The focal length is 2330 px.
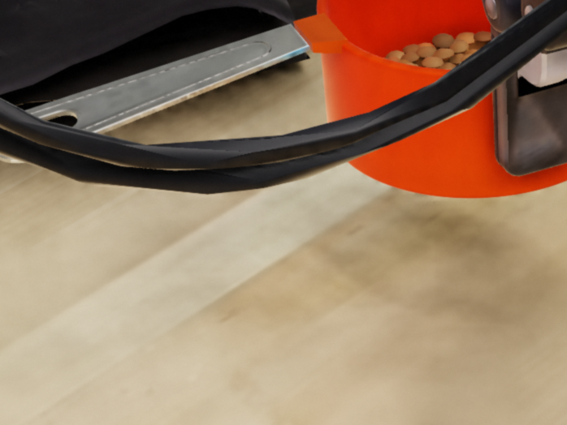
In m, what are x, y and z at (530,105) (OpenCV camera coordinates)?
(0.054, -0.023, 0.508)

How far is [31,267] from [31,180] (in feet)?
0.138

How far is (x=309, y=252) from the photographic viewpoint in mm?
597

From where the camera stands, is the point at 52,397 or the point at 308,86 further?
the point at 308,86

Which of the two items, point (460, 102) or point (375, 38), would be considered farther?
point (375, 38)

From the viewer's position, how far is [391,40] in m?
0.579

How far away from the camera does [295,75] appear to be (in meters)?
0.673

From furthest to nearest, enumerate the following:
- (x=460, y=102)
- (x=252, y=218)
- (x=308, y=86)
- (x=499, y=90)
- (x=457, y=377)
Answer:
(x=308, y=86) → (x=252, y=218) → (x=457, y=377) → (x=499, y=90) → (x=460, y=102)

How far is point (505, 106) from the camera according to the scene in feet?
1.662

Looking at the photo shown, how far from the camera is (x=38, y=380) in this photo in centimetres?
55.9

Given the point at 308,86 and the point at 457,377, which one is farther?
the point at 308,86

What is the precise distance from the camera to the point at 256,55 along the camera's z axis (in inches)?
20.70

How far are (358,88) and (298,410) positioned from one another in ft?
0.252

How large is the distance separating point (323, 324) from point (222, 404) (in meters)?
0.038

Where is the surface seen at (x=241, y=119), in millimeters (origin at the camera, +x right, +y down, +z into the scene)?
(-12, -26, 654)

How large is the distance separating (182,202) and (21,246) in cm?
4.5

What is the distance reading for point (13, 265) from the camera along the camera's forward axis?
60.0 centimetres

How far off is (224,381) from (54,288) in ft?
0.201

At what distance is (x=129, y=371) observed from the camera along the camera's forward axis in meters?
0.559

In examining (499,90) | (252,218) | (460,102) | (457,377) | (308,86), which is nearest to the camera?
(460,102)

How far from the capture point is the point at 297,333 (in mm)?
568

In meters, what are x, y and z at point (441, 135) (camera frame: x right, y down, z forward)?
(0.035, -0.017, 0.521)
